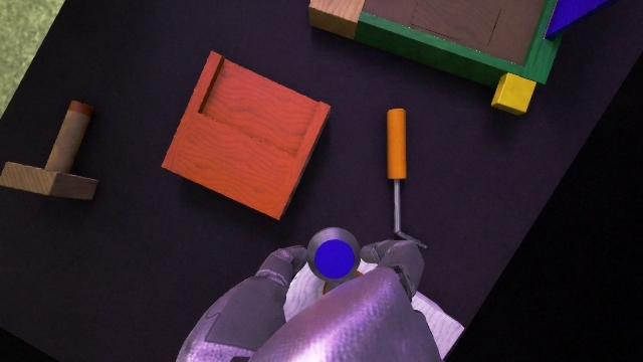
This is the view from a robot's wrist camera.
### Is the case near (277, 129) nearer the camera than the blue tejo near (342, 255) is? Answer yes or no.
no

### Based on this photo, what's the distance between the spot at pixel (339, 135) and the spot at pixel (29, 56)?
58.0 inches

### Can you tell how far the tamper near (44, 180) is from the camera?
10.0 inches

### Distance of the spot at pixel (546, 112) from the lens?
11.9 inches

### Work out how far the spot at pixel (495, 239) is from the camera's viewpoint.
12.2 inches

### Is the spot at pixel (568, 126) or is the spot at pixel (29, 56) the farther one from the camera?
the spot at pixel (29, 56)

